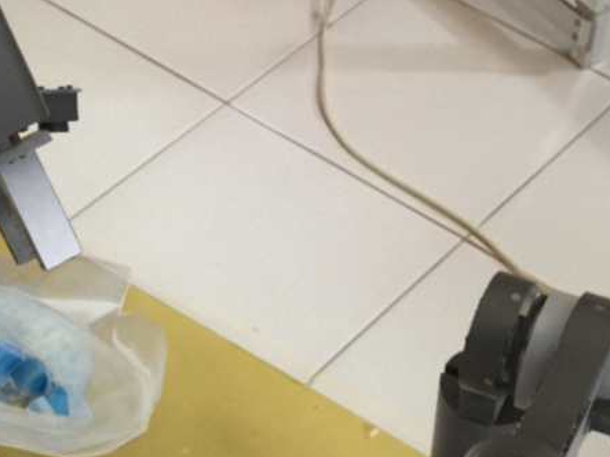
Prompt: Tell me the distance from the camera to the spot at pixel [3, 116]. Answer in meters. Leave out the unit.
Response: 1.01

Prompt: How much distance separates the camera from the spot at pixel [497, 72]? Answer in meters. Leave out the unit.
Response: 2.07

Prompt: Report the depth value at the spot at pixel [207, 293]. Answer in meters. Leave out the unit.
Response: 1.81

Prompt: What's the z-distance of the spot at pixel [270, 158] from the camera? Answer in meters. Leave out the unit.
Response: 1.95

Prompt: Find the distance between the spot at pixel [455, 51] and the camera. Answer in meters. Leave out the unit.
Response: 2.09

Prompt: is the spot at pixel [318, 139] further away than 3.5 metres from cam
Answer yes or no.
Response: No

Prompt: How far does the camera sit from the spot at pixel [573, 114]? Answer in meters. Leave out the unit.
Response: 2.02

